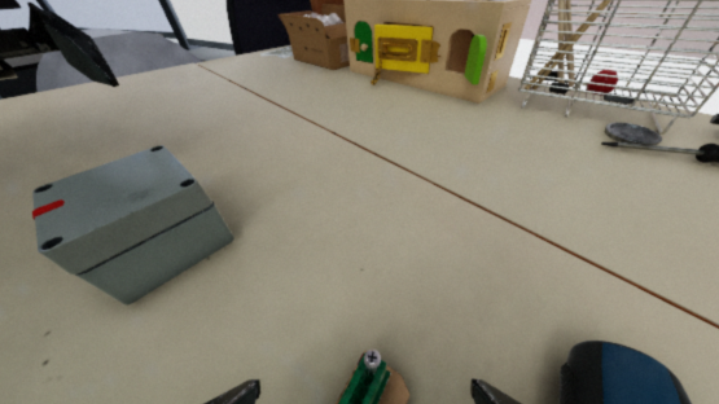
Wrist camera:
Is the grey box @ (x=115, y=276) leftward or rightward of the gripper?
left

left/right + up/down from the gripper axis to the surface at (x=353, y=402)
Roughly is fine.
1 centimetre to the left / 4 centimetres down

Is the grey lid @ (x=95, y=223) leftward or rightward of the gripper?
left

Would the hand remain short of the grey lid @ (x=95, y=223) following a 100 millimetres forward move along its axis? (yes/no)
no

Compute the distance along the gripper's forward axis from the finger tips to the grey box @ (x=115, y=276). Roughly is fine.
7 centimetres

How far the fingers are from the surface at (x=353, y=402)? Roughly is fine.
5 centimetres

